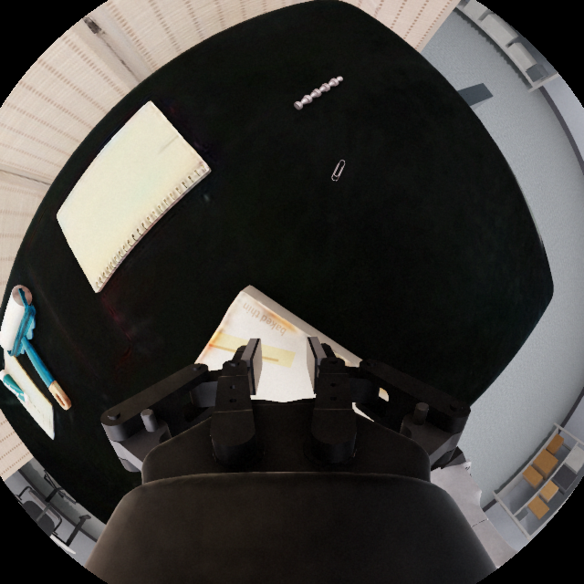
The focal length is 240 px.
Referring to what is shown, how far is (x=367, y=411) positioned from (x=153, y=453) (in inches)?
3.61

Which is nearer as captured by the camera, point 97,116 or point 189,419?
point 189,419

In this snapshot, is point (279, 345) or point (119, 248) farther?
point (119, 248)

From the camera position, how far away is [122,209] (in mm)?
218

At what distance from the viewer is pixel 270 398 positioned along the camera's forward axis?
210 mm

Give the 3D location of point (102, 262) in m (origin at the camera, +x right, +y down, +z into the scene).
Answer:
(-0.232, -0.036, 0.225)

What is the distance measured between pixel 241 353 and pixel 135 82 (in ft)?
1.90

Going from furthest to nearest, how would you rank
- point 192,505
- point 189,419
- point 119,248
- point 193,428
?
1. point 119,248
2. point 189,419
3. point 193,428
4. point 192,505

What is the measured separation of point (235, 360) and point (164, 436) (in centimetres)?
5.2

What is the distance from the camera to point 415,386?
0.267 feet

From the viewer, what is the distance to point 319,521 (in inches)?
0.64

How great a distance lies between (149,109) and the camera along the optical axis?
0.20 m

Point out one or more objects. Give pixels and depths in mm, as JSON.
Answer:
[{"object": "beaded rod", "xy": [327, 87], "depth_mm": 204}, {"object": "lint roller", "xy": [23, 307], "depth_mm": 205}]

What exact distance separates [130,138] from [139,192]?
0.08 metres

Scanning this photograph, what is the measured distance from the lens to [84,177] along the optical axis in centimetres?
20.7

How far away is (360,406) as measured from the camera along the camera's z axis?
4.11 inches

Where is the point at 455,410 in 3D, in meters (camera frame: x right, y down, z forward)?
(0.056, 0.040, 0.061)

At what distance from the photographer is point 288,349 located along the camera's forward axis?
20.4 centimetres
